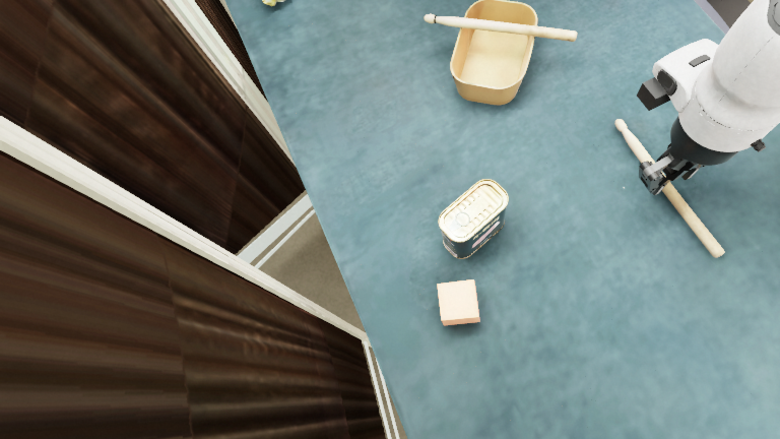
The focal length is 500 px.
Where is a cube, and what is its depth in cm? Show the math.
Location: (451, 306)
Edges: (455, 281), (461, 323)
Size in pixels = √((461 - 455)² + (323 - 281)²) = 42 px
Physical size ≈ 5.9 cm
Distance from the camera = focal length × physical size / size in pixels = 500 × 5.9 / 42 = 70.2 cm
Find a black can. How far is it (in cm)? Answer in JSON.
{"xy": [473, 224], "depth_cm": 65.8}
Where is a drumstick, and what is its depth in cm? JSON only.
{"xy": [699, 228], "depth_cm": 67.7}
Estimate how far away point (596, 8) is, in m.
0.837
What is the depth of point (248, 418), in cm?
50.1
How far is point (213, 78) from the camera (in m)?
0.896
